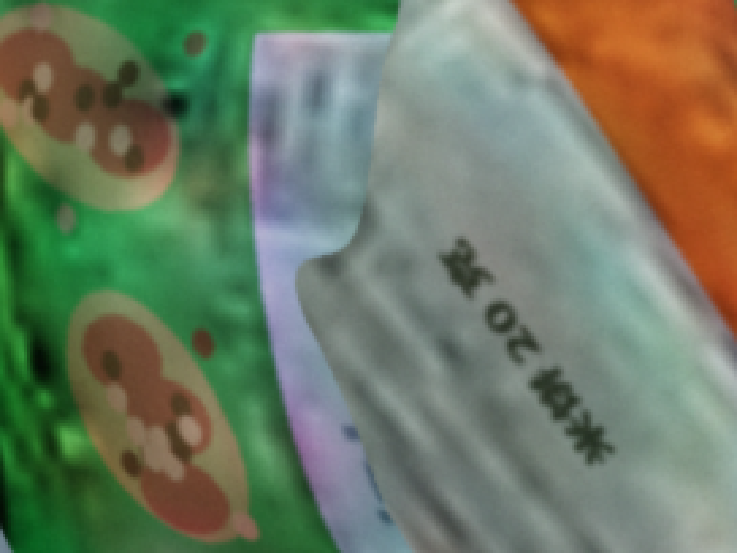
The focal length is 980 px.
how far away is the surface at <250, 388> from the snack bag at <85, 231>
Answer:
around 0.032 m
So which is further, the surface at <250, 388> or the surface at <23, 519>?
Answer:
the surface at <23, 519>
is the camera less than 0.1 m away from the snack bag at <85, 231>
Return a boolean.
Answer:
false
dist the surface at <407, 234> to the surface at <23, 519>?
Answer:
around 0.082 m
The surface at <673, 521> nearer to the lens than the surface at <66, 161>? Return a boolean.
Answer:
true
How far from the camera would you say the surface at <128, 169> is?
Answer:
around 0.152 m
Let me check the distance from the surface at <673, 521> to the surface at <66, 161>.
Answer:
around 0.100 m
